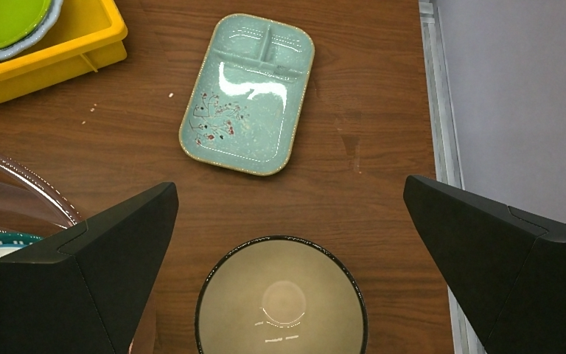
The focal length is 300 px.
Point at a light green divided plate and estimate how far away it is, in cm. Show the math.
Position in the image: (247, 72)
Endpoints: (196, 80), (301, 106)
Apparent span = √((301 − 196)² + (106 − 80)²) = 108 px
True span ≈ 13.6 cm
Distance = focal length × true span / apparent span = 300 × 13.6 / 108 = 37.8 cm
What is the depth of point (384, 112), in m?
0.411
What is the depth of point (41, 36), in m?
0.345
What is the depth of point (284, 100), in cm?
39.1
